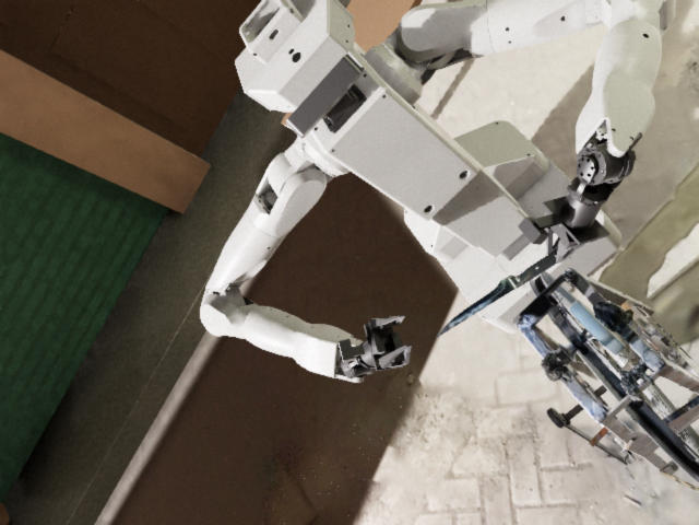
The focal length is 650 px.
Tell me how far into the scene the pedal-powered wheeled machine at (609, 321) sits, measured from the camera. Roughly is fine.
114 centimeters
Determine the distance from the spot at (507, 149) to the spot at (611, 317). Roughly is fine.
103 centimeters
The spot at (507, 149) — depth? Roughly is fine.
206 centimeters
